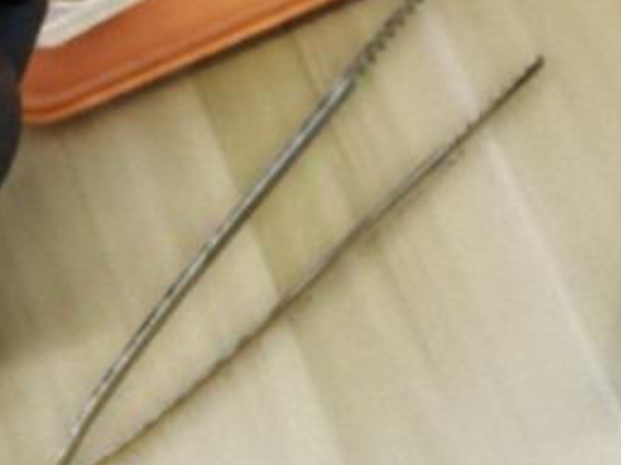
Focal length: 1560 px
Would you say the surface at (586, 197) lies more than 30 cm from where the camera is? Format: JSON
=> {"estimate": true}
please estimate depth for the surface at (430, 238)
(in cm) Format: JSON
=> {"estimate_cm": 52.5}
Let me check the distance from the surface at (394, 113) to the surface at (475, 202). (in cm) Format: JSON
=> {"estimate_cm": 4.2}
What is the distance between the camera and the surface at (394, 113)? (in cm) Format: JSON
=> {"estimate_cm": 53.8}
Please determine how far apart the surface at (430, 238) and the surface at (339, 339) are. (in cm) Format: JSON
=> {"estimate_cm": 4.6}
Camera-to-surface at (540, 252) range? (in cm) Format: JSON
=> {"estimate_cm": 52.3}
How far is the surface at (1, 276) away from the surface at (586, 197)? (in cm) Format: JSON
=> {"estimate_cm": 19.9}
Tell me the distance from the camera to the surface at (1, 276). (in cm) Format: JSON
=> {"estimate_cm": 52.6}
